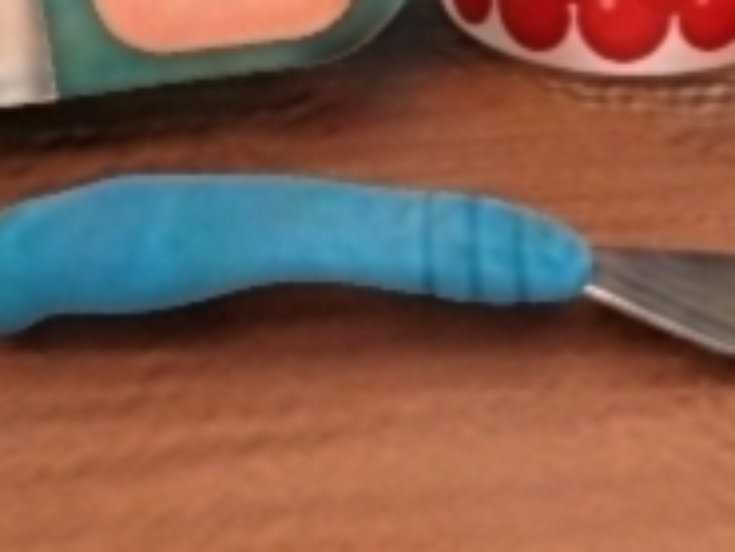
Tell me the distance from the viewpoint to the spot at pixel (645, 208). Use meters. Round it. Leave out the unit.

0.24

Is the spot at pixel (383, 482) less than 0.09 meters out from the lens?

no

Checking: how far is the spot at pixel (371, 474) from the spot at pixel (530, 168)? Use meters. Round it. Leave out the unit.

0.07

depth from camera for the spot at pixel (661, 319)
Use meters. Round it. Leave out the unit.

0.20

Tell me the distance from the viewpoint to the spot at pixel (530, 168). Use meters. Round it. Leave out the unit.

0.25

